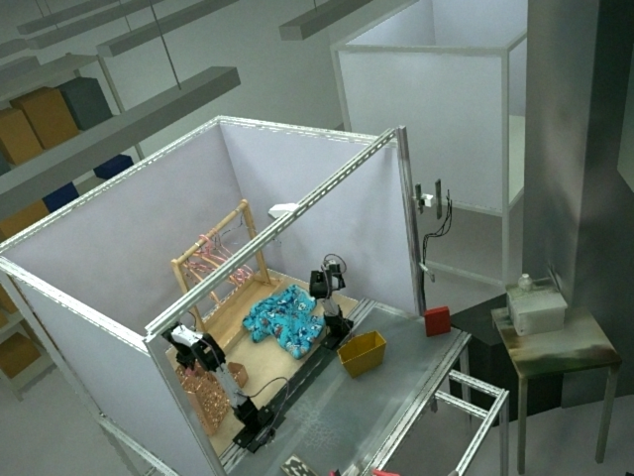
### Depth reading at the surface at (301, 170)? Tell me briefly.
Approximately 2.60 metres.

### Please report the distance between the lens and the surface at (363, 448). Tell me briefly.
Close to 2.13 metres.

### Which is nearer to us in this shot, the blue patterned garment at (291, 303) or the yellow storage bin at (359, 357)? Tell me briefly.
Looks like the yellow storage bin.

### Is the red carton at (441, 324) less than 1 metre out from the lens?
no

### depth of the surface at (51, 269)
Tell me briefly.
About 2.28 metres from the camera.

